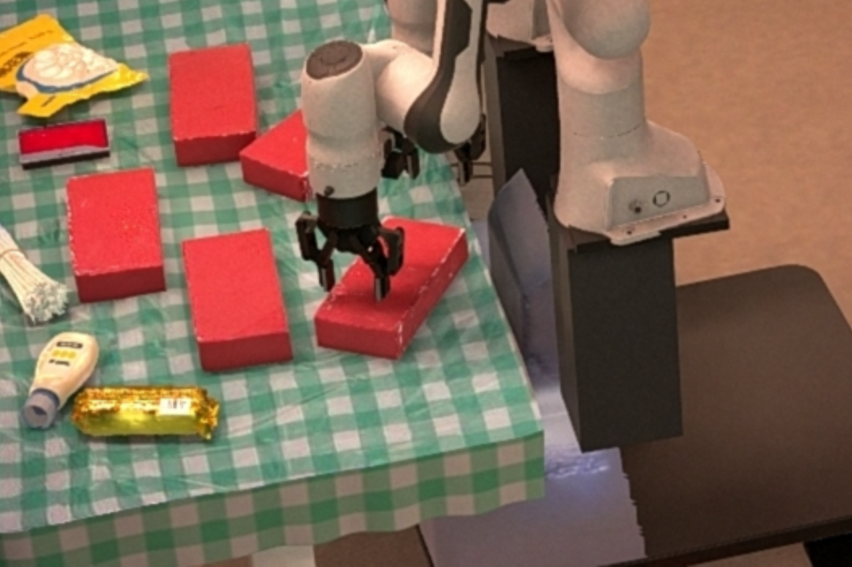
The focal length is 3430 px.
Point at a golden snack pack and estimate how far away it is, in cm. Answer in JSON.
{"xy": [125, 417], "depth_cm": 412.6}
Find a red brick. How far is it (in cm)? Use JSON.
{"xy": [225, 328], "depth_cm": 424.7}
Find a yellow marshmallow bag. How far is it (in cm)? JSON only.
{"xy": [60, 60], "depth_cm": 481.9}
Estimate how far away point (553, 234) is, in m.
4.534
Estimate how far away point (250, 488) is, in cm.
405.0
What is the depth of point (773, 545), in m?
4.794
